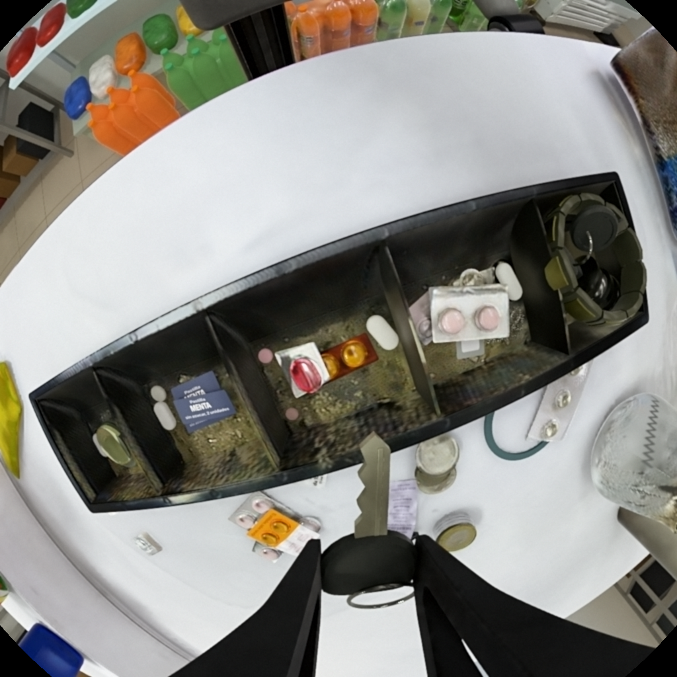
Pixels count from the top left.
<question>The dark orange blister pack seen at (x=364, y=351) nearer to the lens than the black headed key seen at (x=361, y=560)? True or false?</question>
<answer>False</answer>
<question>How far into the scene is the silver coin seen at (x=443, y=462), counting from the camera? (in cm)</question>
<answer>14.3</answer>
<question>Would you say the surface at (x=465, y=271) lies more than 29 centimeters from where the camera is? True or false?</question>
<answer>False</answer>
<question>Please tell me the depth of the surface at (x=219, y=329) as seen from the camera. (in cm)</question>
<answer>11.2</answer>
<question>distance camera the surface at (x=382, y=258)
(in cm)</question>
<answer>11.0</answer>
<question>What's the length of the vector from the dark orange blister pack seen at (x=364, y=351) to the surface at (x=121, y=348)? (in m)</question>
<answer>0.107</answer>
